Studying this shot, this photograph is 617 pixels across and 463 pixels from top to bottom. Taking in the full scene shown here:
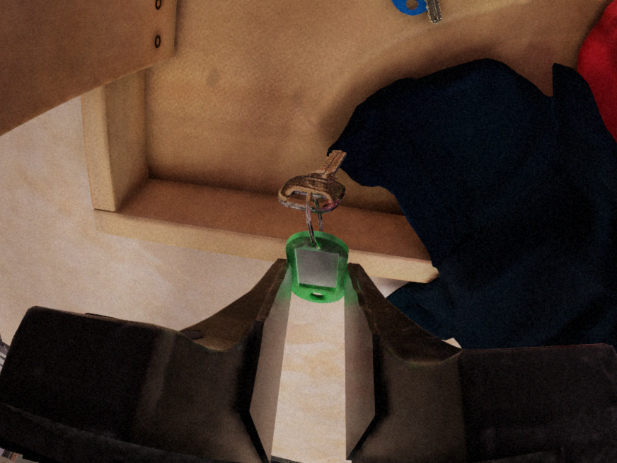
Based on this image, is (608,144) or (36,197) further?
(36,197)

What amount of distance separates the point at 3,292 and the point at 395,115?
42.1cm

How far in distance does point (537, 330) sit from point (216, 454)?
16.7cm

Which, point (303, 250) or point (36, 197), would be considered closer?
point (303, 250)

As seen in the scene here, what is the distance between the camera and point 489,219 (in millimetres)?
175

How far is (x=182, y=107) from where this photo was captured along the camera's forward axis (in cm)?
20.4

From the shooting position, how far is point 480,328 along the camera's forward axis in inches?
7.22

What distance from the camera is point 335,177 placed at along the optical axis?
0.150 metres

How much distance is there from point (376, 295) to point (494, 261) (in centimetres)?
9.5

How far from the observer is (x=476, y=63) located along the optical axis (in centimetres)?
16.4

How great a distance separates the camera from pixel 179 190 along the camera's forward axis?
22.2 cm

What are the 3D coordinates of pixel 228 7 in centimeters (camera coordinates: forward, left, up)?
(17.4, 4.2, 11.8)

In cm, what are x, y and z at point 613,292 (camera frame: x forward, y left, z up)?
(13.4, -14.1, -2.8)

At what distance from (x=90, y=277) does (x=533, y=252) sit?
0.328 meters

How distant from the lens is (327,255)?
0.133 m

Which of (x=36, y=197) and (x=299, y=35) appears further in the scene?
(x=36, y=197)

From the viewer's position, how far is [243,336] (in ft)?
0.246

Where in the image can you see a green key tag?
[328,260]
